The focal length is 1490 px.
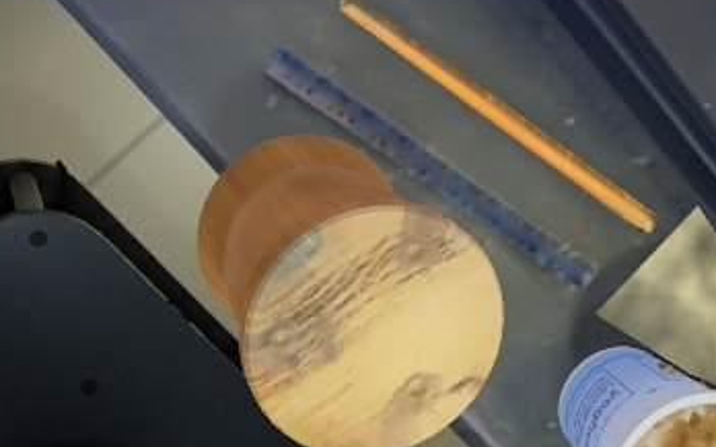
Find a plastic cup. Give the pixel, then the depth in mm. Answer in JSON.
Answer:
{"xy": [663, 427], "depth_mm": 608}

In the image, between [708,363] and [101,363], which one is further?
[101,363]

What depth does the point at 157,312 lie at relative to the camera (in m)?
1.102

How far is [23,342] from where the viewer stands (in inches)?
42.49

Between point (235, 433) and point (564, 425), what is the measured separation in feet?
1.750

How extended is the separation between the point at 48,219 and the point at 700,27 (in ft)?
1.916

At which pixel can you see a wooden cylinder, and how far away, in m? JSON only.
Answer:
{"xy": [317, 320], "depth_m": 0.496}

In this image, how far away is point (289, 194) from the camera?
1.759 ft

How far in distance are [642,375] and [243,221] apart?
0.190 meters

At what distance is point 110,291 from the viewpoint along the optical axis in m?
1.086

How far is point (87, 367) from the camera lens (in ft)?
3.607

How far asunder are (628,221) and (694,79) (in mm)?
70

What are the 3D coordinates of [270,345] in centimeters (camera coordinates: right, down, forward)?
(-2.9, 4.0, 49.4)

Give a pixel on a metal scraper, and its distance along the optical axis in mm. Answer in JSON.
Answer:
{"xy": [665, 312], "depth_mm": 662}

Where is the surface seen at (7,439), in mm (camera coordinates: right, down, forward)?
(-260, 160, 1099)

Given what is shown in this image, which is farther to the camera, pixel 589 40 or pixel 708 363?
pixel 708 363

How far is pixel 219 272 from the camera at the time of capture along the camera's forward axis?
1.921 feet

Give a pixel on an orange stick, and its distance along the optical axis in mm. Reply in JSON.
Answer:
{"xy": [645, 225], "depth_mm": 642}

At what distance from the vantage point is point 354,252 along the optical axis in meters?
0.492

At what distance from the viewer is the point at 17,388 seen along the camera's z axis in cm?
108.9

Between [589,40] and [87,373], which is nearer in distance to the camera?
[589,40]
